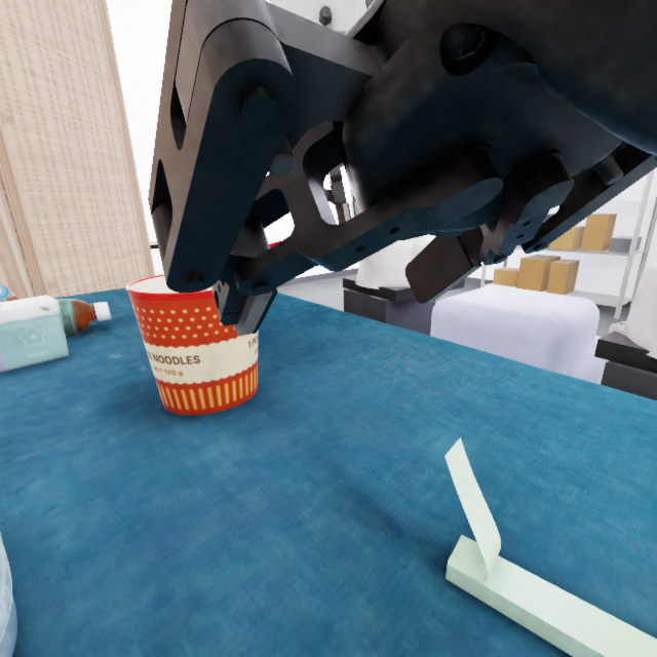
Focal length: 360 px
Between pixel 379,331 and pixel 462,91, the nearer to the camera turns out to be pixel 462,91.
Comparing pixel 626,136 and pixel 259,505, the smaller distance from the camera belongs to pixel 626,136.
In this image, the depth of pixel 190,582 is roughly 173 millimeters.
